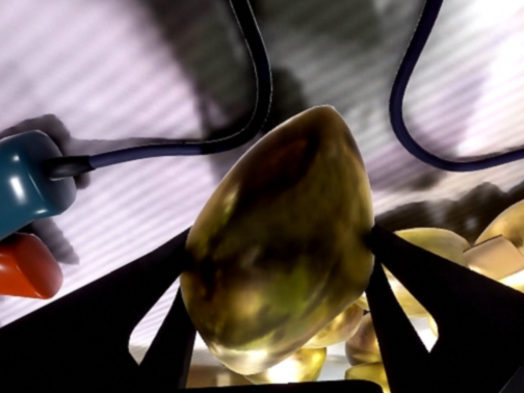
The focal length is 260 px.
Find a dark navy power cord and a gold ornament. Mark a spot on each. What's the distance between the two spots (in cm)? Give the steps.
Dark navy power cord: pixel (404, 138), depth ≈ 11.9 cm
Gold ornament: pixel (295, 224), depth ≈ 8.1 cm
Difference across the image ≈ 6.3 cm
Depth difference = 11.9 - 8.1 = 3.8 cm
Straight-line distance = √(difference across the image² + depth difference²) = √(6.3² + 3.8²) = 7.4 cm
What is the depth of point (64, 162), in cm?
10.3
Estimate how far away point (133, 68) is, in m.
0.10
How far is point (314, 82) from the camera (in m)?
0.11
